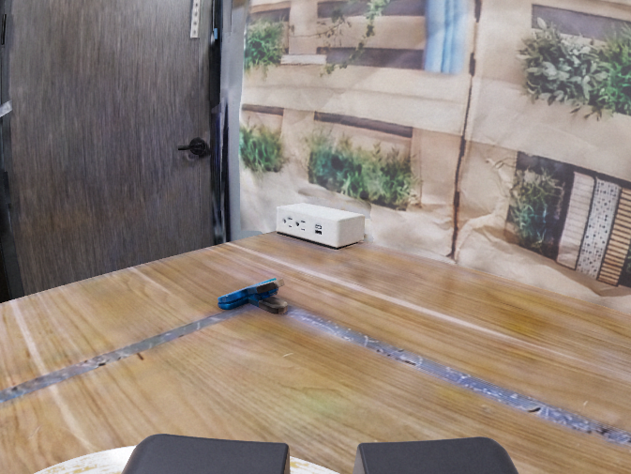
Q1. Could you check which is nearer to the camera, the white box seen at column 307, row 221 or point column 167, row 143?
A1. The white box seen at column 307, row 221.

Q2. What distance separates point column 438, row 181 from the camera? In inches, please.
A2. Approximately 22.0 inches.

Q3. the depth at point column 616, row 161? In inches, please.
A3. Point column 616, row 161 sits about 15.5 inches away.

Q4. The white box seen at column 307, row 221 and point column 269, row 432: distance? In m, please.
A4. About 0.447 meters, straight-line.

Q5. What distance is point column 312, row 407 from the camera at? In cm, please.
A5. 27.6 centimeters, roughly.

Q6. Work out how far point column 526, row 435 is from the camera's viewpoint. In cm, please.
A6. Estimated at 23.7 centimeters.

